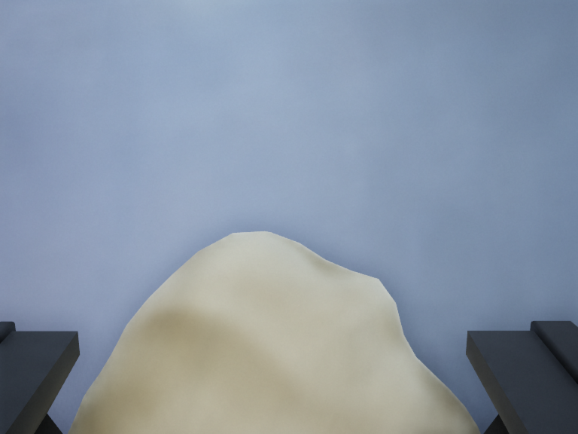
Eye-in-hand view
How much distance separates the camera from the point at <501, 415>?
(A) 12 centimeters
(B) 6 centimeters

(B) 6 centimeters

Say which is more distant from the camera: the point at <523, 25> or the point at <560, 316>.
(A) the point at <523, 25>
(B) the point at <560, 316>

(A) the point at <523, 25>

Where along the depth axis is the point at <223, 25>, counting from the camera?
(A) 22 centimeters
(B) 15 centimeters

(B) 15 centimeters

